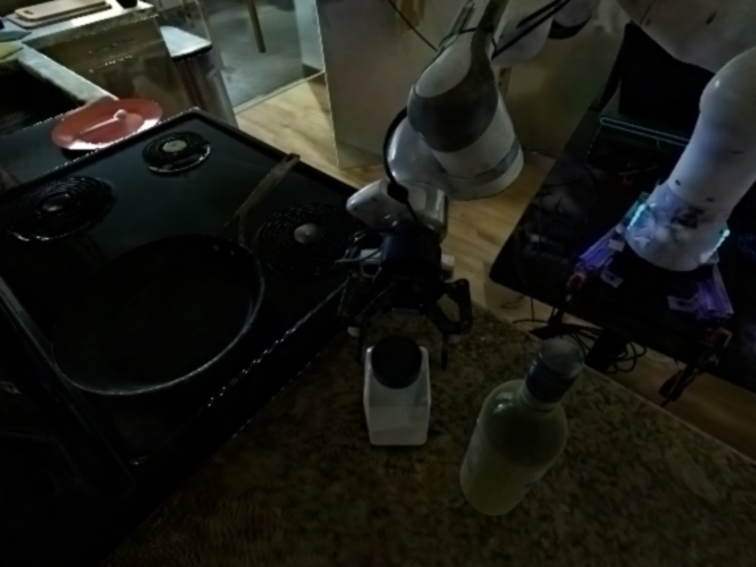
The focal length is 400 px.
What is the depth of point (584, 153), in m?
1.169
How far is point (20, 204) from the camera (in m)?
0.787
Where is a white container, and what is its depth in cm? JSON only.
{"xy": [389, 414], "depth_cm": 45.2}
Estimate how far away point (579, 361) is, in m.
0.266
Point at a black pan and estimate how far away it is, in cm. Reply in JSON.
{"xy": [205, 304], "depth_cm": 60.4}
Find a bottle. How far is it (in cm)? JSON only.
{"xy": [504, 436], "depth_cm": 32.8}
